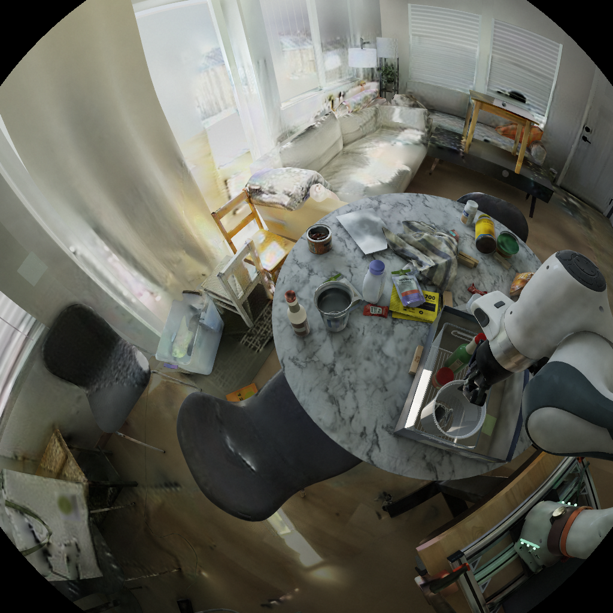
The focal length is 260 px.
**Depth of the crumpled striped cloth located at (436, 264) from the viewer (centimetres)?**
68.0cm.

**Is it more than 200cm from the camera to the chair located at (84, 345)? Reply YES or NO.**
NO.

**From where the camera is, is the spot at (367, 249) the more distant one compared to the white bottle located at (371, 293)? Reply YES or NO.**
YES.

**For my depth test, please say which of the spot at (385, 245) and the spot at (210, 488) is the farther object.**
The spot at (385, 245).

